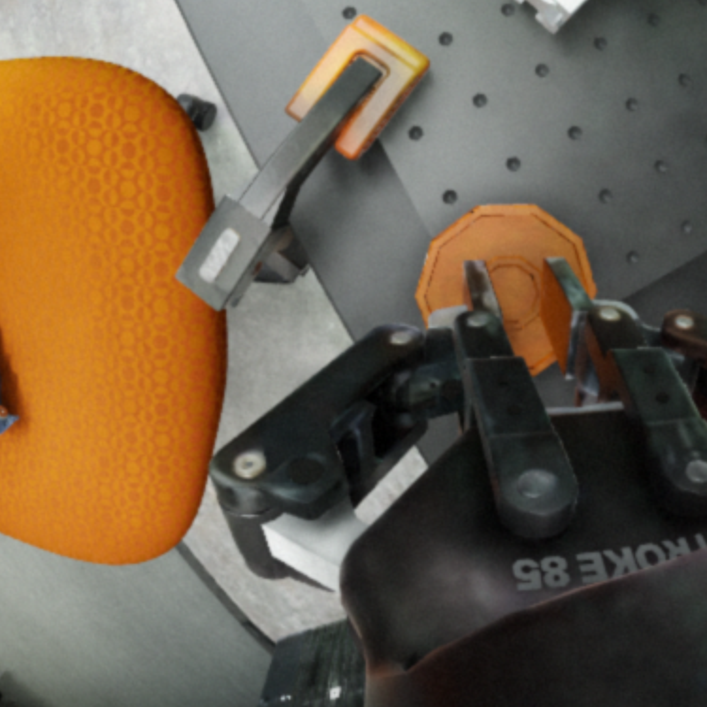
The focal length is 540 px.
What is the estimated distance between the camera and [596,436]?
0.088 m

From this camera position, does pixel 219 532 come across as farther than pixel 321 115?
Yes

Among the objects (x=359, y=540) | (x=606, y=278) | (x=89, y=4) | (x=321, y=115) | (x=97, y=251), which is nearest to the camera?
(x=359, y=540)

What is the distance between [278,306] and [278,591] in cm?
69.1

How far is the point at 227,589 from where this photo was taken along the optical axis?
1.229 metres

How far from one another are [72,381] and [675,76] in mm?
494

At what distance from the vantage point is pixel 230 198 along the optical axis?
0.159 m

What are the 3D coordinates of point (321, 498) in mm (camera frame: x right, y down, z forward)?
(-5, 23, 83)

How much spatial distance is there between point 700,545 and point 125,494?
1.636ft

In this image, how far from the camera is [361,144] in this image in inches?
6.53

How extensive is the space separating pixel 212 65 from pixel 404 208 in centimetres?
9.6

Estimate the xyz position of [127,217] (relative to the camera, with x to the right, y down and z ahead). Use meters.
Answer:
(-0.183, -0.102, 0.397)

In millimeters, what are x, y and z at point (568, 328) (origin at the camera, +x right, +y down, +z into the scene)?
(55, -5, 132)

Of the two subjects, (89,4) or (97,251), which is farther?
(89,4)

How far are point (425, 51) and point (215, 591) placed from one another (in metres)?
1.323

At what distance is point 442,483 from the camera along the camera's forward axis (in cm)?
8.4

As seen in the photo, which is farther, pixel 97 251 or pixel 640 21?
pixel 97 251

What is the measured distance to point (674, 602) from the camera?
35 millimetres

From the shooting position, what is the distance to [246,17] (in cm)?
17.9

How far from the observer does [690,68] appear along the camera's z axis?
15.1 centimetres

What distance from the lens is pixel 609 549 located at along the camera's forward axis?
2.67 inches

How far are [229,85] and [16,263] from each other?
0.353 metres

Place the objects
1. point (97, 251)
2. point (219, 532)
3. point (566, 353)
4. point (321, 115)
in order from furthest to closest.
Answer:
point (219, 532) → point (97, 251) → point (321, 115) → point (566, 353)
